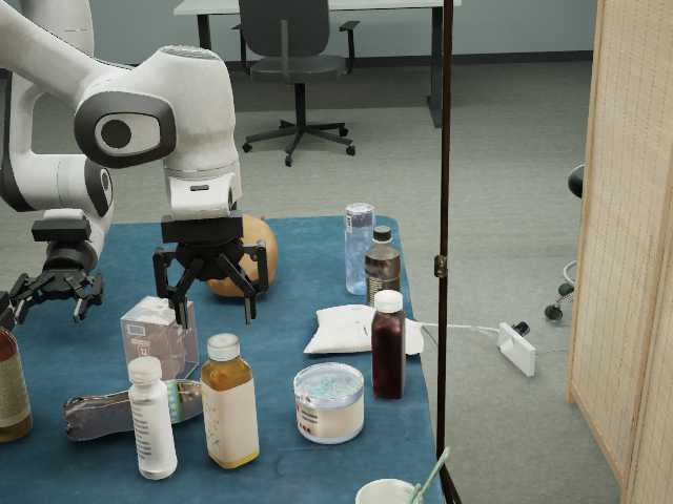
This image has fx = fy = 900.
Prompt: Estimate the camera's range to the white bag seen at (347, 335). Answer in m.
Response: 1.46 metres, roughly.

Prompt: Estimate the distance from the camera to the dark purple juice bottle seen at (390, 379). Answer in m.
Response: About 1.32 metres from the camera.

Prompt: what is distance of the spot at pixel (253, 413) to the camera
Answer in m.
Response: The spot at pixel (253, 413) sits about 1.19 metres away.

